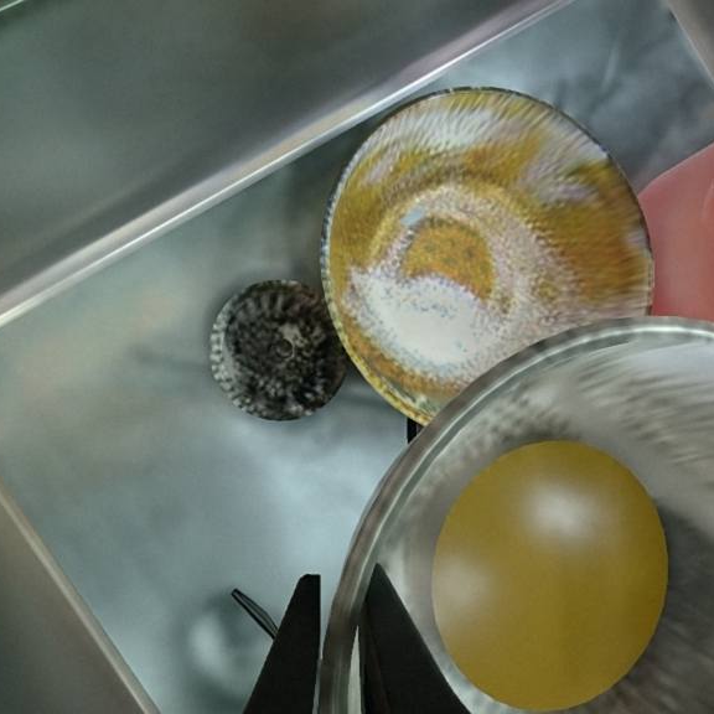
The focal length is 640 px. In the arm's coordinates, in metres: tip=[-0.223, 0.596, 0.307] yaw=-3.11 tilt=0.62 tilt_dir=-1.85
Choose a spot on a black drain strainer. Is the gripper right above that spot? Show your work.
Black drain strainer: at (278, 331)
Going straight down, the gripper lands at: (235, 467)
Offset right in the image ≈ 0.021 m
Offset up in the image ≈ 0.070 m
Image right, in the arm's axes = (cos(yaw), sin(yaw)) = (cos(-3.11), sin(-3.11)) = (-1.000, -0.032)
Image up, in the arm's axes = (-sin(yaw), cos(yaw)) = (0.032, -1.000)
Move = offset right · image right + offset up · image up = 0.021 · (-1.000, -0.032) + 0.070 · (0.032, -1.000) = (-0.019, -0.071) m
Goal = tip + move = (-0.223, 0.596) + (-0.019, -0.071) = (-0.242, 0.525) m
Distance to move = √((-0.019)² + (-0.071)²) = 0.073 m
Lined up (within 0.02 m)? 0.073 ≥ 0.02, so no
